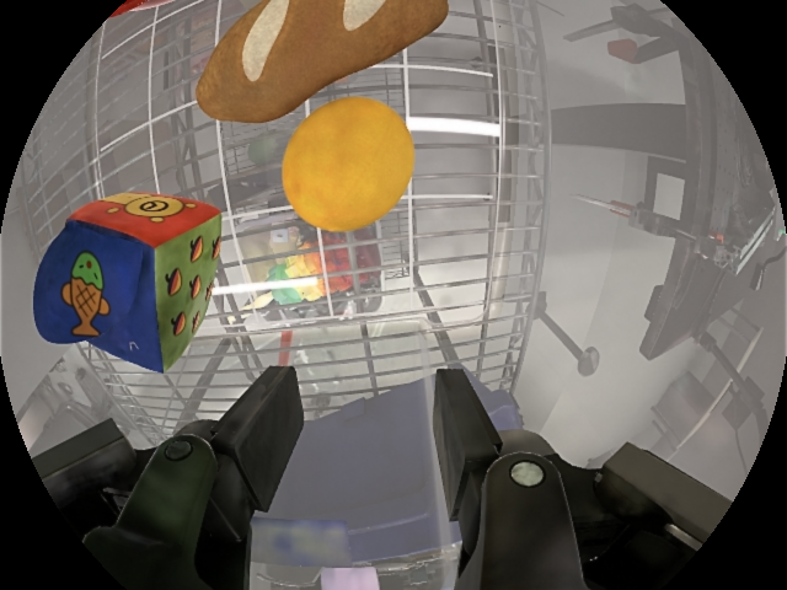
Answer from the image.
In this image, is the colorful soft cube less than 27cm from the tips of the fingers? Yes
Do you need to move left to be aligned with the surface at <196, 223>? Yes
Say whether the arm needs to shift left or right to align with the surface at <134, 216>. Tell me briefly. Left, I think.
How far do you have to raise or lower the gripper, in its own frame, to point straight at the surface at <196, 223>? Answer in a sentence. It's 6.0cm up in the gripper's frame.
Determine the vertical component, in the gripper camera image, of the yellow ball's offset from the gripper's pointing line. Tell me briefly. Looks like 8.2cm up.
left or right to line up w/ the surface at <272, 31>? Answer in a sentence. I'm going with left.
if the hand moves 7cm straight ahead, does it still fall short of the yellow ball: No
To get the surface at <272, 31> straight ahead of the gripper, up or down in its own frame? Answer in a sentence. It's up in the gripper's frame.
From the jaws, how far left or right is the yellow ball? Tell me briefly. Close to 0.7cm left.
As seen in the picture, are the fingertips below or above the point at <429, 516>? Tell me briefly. The fingertips appear above the point at <429, 516> in the picture.
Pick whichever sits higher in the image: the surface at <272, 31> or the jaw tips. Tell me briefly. In the image, the surface at <272, 31> appears higher than the jaw tips.
